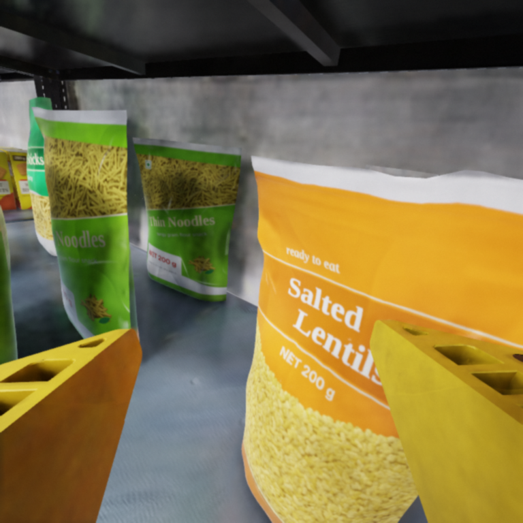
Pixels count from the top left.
I wonder which is closer to the gripper fingertips, the green noodle bag at column 171, row 182 or the spot at column 425, row 133.

It's the spot at column 425, row 133 that's closer.

Work out how far the gripper fingertips are from the spot at column 267, row 131. Report lengths in mm.

Around 408 mm, I'd say.

How far sideways must you move the gripper to be aligned with the spot at column 393, row 7 (mm)?

Maybe 115 mm right.

What is the remaining forward travel for the fingers to reach the spot at column 393, row 7 (mm)?

217 mm or so.

In the gripper's own frame, what's the up/down move from the current aim to the spot at column 393, row 7 (mm)?

Approximately 139 mm up.

